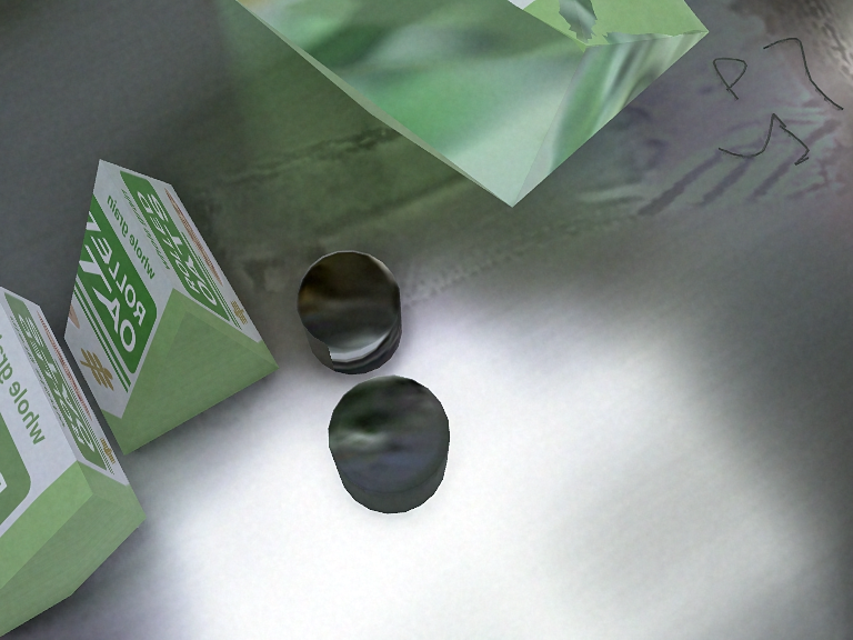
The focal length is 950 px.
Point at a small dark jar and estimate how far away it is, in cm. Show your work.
Pixel: (385, 447)
Edges: (335, 464), (448, 422)
Apparent size = √((448 - 335)² + (464 - 422)²) = 121 px
Physical size ≈ 4.3 cm
Depth = focal length × physical size / apparent size = 950 × 4.3 / 121 = 33.8 cm
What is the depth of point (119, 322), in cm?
34.1
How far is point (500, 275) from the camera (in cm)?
40.7
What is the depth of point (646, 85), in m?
0.336
